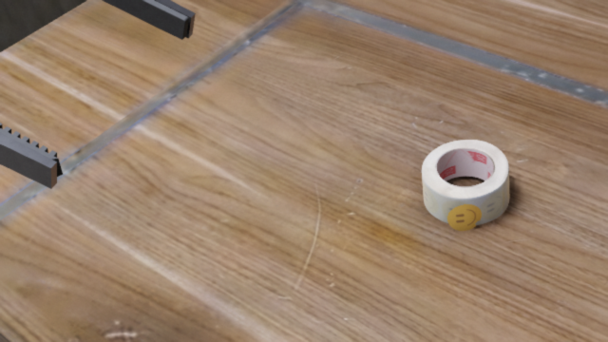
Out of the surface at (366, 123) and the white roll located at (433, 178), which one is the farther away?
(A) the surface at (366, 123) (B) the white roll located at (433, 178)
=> (A)
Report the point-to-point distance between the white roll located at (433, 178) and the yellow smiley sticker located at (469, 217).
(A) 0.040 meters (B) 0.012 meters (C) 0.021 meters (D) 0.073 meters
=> (A)
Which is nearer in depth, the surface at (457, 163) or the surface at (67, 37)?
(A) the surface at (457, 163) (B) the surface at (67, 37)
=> (A)
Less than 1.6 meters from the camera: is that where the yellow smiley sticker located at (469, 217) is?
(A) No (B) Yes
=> (B)
